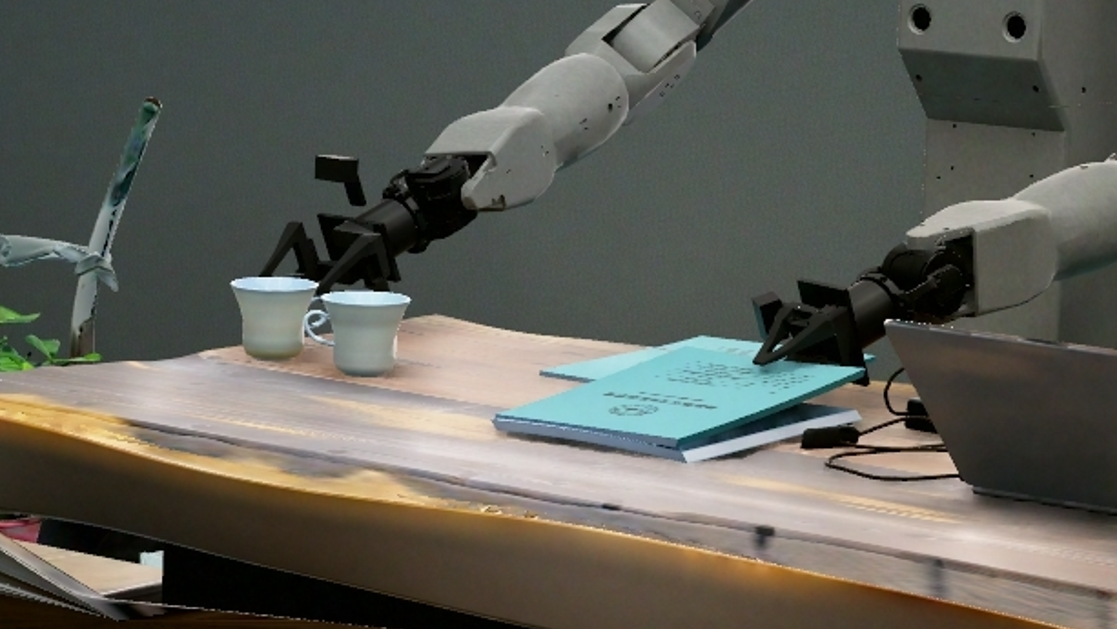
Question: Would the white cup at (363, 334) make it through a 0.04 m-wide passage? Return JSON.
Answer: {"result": false}

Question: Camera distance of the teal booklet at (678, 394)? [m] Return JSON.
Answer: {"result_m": 4.42}

